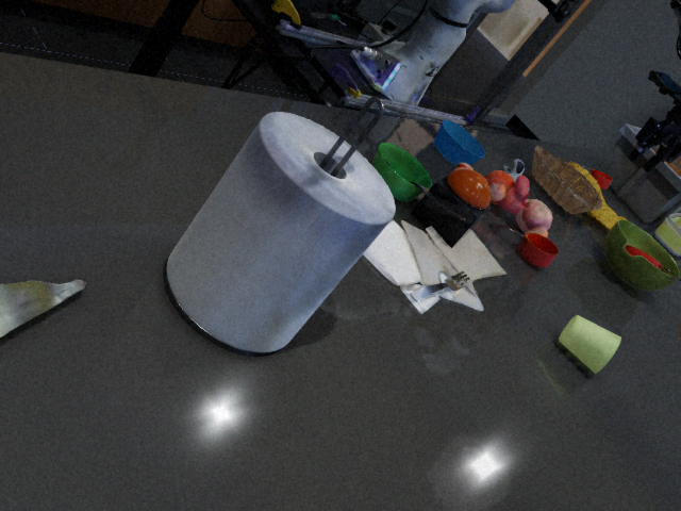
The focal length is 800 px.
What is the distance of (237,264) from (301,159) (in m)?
0.13

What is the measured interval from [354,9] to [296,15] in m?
0.61

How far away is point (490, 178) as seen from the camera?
1.67m

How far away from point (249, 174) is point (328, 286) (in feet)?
0.50

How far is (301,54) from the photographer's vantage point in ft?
6.33

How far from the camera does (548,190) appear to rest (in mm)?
1994

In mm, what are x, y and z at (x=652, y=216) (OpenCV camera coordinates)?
(913, -114, 2347)

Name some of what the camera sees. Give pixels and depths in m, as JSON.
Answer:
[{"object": "red measuring cup", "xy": [540, 244], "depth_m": 1.637}, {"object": "green bowl", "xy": [651, 276], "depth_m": 1.786}, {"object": "wicker basket", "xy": [567, 193], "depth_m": 1.949}, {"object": "napkin", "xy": [466, 258], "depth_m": 1.420}, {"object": "paper towel roll", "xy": [218, 278], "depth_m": 0.838}]

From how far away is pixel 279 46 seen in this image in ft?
6.18

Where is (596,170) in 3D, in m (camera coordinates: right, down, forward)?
(0.746, -0.247, 2.341)

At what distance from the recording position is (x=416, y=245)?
1341 millimetres

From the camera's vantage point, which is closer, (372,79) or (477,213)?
(477,213)

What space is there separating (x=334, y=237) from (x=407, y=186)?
0.62m

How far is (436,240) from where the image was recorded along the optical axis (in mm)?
1394

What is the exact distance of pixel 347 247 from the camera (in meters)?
0.81

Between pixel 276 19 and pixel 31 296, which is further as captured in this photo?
pixel 276 19

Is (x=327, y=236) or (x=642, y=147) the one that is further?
(x=642, y=147)

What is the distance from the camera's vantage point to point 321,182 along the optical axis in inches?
31.53
